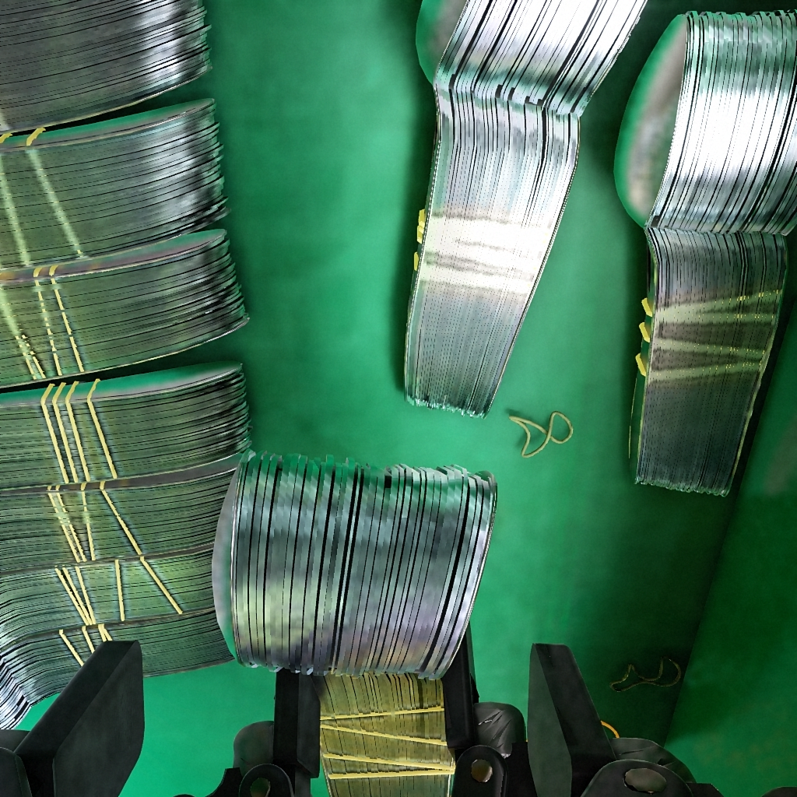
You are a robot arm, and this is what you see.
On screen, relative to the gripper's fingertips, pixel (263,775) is lower.
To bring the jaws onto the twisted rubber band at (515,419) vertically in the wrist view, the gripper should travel 0.016 metres up.
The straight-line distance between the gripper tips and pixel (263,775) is 0.062 metres.
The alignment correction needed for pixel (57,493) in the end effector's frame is 0.123 metres left and 0.014 metres down.
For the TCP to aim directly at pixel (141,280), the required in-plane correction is 0.074 metres left and 0.070 metres up.
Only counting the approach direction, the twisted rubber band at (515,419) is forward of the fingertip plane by 0.170 metres.
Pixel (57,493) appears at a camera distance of 0.332 metres.
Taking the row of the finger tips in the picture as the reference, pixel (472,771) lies below it.
